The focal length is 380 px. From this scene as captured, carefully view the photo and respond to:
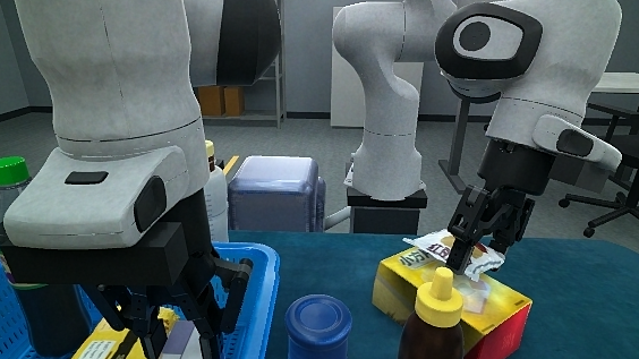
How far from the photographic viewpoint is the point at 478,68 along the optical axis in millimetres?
427

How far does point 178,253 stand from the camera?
0.211 metres

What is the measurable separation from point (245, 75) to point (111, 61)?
0.440ft

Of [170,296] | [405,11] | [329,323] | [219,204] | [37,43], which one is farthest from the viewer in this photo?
[405,11]

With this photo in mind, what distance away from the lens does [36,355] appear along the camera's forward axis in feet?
1.458

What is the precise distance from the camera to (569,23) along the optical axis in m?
0.394

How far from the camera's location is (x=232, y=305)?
0.959ft

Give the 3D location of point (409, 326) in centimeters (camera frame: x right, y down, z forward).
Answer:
(8.3, 13.7, 35.3)

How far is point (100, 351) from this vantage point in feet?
1.274

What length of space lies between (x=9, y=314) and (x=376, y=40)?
2.247ft

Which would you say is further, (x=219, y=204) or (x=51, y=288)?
(x=219, y=204)

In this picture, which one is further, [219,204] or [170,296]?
[219,204]

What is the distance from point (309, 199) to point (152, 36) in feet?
2.257

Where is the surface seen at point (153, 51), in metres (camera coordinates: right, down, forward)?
(-0.090, -0.069, 0.203)

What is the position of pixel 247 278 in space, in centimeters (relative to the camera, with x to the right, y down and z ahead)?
(-5.5, 7.5, 28.6)

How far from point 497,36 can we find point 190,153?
0.352 meters

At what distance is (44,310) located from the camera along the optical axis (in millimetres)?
409

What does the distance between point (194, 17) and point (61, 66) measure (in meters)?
0.111

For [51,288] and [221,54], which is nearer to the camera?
[221,54]

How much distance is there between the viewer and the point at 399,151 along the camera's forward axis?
78.6cm

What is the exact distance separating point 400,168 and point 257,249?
42.0cm

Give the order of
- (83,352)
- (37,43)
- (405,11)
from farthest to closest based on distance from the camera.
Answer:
1. (405,11)
2. (83,352)
3. (37,43)

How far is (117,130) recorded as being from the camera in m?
0.206
